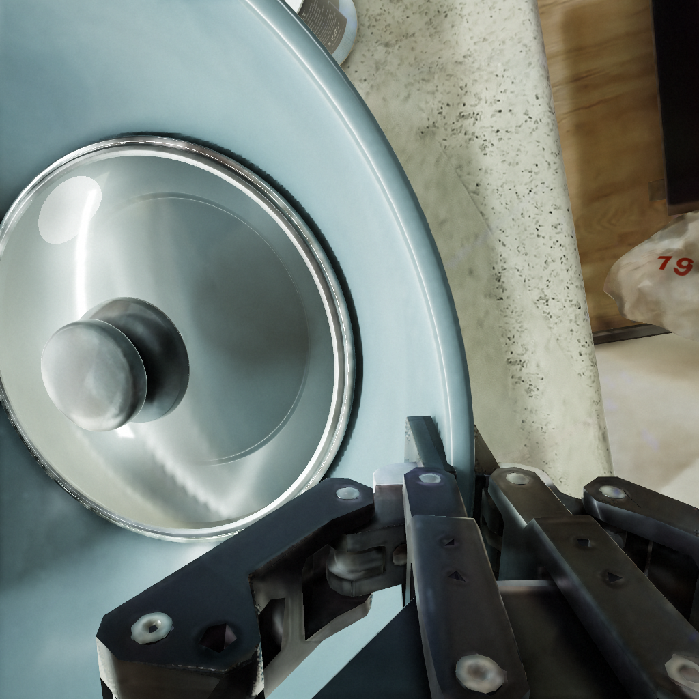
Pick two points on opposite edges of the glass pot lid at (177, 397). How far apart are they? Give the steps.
Actual size ≈ 18.5 cm
Opposite edges: (177, 139), (177, 541)
Apparent size = 541 − 139 = 402 px
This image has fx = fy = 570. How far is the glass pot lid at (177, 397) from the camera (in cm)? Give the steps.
Depth = focal length × actual size / apparent size = 570 × 18.5 / 402 = 26.2 cm
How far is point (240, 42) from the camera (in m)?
0.162
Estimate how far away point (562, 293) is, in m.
0.541
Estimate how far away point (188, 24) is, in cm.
17.3
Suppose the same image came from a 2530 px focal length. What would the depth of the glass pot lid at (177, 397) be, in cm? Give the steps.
Depth = focal length × actual size / apparent size = 2530 × 18.5 / 402 = 116.4 cm
